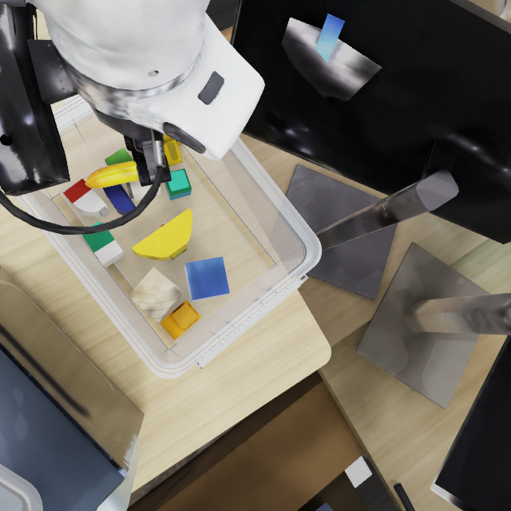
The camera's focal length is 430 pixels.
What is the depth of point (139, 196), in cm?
60.3
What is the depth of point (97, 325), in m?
0.584
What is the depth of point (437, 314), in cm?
73.4
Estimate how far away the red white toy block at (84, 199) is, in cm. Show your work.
Actual span ≈ 5.5 cm
Edge pixels: (72, 185), (100, 217)
Apparent span = √((100 - 72)² + (217 - 185)²) = 43 px
Depth = focal length · actual span / apparent span = 430 · 5.5 / 43 = 55.0 cm
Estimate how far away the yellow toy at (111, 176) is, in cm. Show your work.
Actual span ≈ 2.6 cm
Edge pixels: (109, 166), (113, 186)
Apparent span = √((113 - 109)² + (186 - 166)²) = 20 px
Depth = focal length · actual span / apparent span = 430 · 2.6 / 20 = 55.9 cm
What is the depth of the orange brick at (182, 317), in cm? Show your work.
Actual span ≈ 4.9 cm
Edge pixels: (167, 331), (193, 308)
Apparent span = √((193 - 167)² + (331 - 308)²) = 35 px
Depth = focal length · actual span / apparent span = 430 · 4.9 / 35 = 60.2 cm
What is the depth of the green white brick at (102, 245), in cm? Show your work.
Actual span ≈ 3.2 cm
Edge pixels: (93, 252), (113, 237)
Apparent span = √((113 - 93)² + (252 - 237)²) = 25 px
Depth = focal length · actual span / apparent span = 430 · 3.2 / 25 = 55.0 cm
